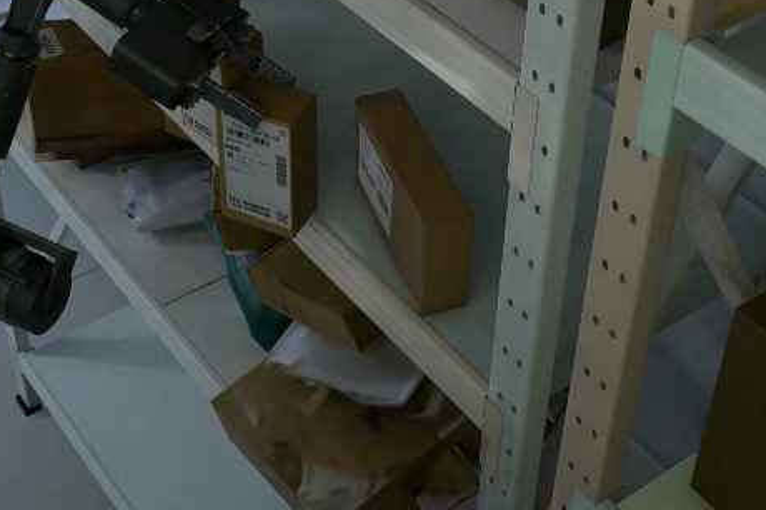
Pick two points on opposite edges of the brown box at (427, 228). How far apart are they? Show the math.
Actual size: about 24.0 cm
Edge pixels: (361, 96), (466, 305)
Apparent size = sqrt((466 - 361)^2 + (305 - 96)^2) = 234 px
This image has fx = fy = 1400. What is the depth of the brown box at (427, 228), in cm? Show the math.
Depth = focal length * actual size / apparent size = 1400 * 24.0 / 234 = 143.6 cm
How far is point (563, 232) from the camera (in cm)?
111.7
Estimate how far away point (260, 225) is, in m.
1.45
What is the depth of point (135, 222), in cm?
219.2
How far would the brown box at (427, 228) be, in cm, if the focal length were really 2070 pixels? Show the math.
Depth = focal length * actual size / apparent size = 2070 * 24.0 / 234 = 212.3 cm
